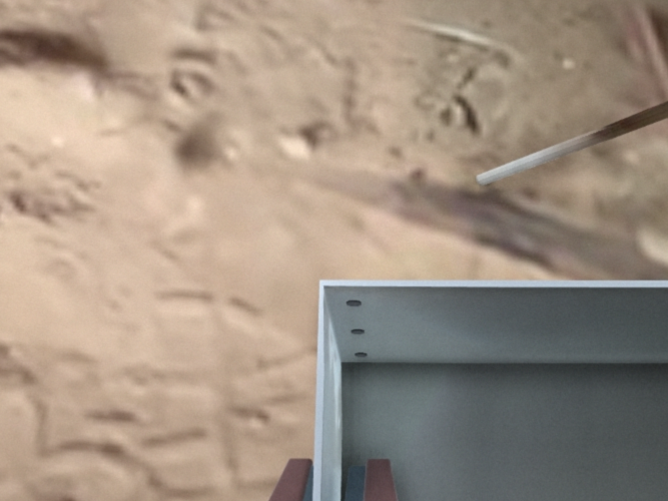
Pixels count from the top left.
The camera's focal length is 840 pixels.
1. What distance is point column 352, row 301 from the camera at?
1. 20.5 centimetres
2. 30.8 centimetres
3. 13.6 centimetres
3
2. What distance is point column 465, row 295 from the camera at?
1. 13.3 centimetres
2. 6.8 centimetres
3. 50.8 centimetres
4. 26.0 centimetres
1
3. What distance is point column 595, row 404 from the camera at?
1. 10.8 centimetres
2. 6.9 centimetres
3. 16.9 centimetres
3
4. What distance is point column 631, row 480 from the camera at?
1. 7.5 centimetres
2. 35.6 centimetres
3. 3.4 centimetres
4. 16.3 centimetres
4
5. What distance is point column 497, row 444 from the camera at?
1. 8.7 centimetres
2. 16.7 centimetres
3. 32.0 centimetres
2
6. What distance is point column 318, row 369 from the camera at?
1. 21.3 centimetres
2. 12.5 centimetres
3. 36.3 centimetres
2
